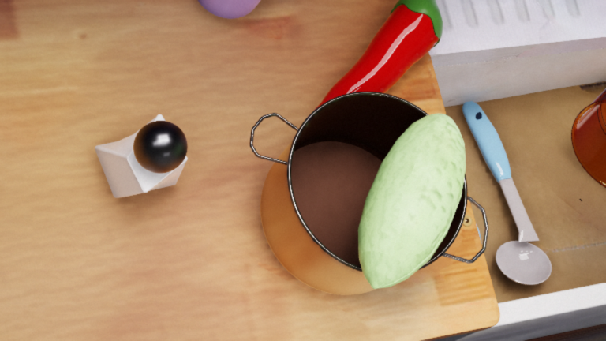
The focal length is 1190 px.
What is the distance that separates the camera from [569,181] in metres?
0.828

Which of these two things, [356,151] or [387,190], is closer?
[387,190]

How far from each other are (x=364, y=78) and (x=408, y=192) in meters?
0.122

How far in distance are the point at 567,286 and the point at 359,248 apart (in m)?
0.265

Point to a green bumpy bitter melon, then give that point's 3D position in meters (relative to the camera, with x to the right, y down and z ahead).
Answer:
(402, 219), at (0.048, 0.023, 0.569)

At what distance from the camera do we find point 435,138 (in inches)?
23.36

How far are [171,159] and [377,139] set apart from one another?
14.2 cm

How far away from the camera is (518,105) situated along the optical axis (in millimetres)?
852

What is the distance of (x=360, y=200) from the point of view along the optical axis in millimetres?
675

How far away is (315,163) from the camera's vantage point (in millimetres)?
674

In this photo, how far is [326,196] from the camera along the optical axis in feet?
2.197

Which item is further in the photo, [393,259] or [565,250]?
[565,250]

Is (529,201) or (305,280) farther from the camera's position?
(529,201)

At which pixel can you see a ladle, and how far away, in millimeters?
(536, 268), 790 millimeters

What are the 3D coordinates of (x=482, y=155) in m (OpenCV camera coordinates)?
(0.125, -0.010, 0.826)

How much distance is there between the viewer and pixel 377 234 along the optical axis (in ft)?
1.874

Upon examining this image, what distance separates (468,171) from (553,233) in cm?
7.1

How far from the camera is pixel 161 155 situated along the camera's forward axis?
578 mm

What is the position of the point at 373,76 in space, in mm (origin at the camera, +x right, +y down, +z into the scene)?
(40, -54, 678)
